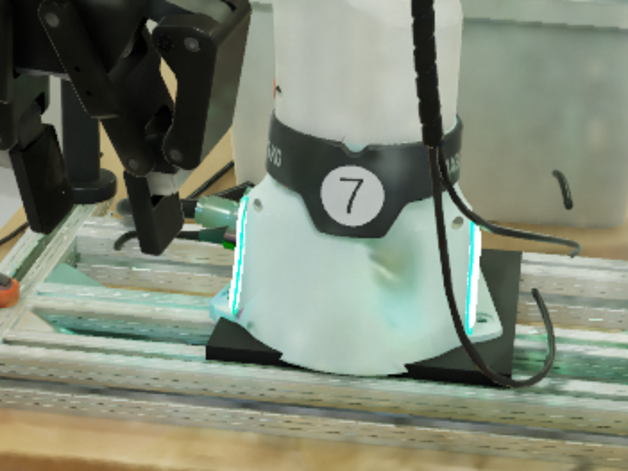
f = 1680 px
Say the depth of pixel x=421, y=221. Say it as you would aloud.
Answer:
One thousand two millimetres
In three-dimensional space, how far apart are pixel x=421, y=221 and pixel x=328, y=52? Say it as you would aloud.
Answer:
One hundred eighteen millimetres
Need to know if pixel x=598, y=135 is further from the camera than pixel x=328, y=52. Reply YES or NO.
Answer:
YES
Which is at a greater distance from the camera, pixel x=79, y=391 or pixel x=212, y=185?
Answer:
Pixel x=212, y=185
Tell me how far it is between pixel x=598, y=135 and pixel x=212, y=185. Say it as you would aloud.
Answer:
Three hundred twenty-eight millimetres
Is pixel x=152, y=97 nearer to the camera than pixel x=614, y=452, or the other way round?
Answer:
Pixel x=152, y=97
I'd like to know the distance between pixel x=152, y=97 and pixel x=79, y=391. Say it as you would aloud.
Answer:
Five hundred millimetres
